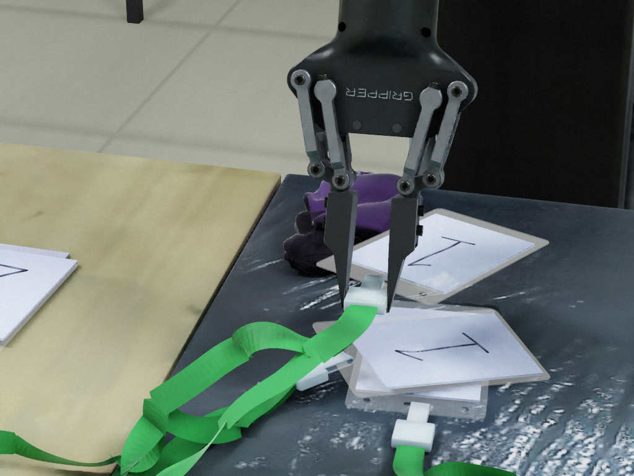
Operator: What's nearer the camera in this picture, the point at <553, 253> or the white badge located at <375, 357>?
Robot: The white badge located at <375, 357>
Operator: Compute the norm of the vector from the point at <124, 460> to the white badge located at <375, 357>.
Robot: 6.7 inches
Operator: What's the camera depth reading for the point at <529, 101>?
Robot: 46.3 inches
